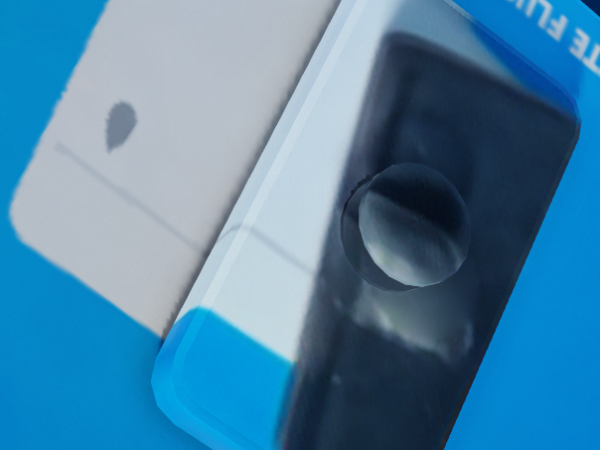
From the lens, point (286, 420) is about 62.8 centimeters away.
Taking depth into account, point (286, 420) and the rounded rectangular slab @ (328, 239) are 5.8 centimeters apart.
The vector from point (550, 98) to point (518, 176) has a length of 3.2 centimeters.
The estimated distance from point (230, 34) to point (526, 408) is 15.2 centimeters.
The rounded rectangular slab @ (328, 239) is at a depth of 65.0 centimeters.
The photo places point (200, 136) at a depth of 65.7 centimeters.
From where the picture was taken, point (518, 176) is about 69.0 centimeters away.
